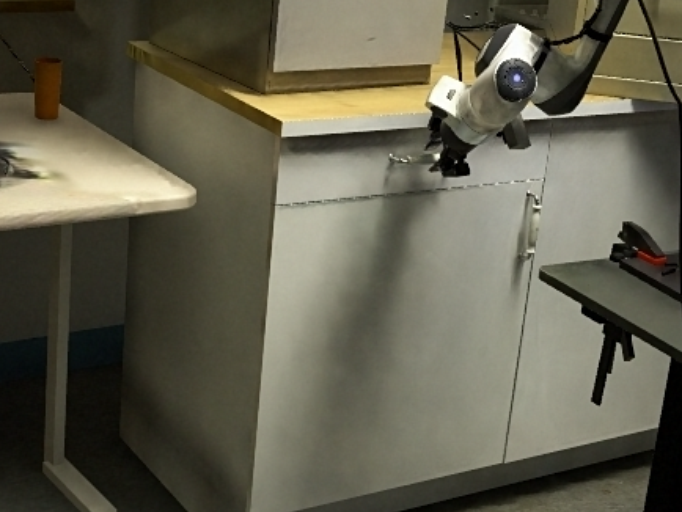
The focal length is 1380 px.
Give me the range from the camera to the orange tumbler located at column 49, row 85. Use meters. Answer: 2.84
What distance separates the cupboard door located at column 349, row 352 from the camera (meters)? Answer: 2.59
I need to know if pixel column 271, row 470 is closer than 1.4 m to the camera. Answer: nope
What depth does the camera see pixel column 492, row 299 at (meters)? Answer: 2.74
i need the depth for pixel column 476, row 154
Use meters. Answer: 2.59
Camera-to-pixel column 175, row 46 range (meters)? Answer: 2.73
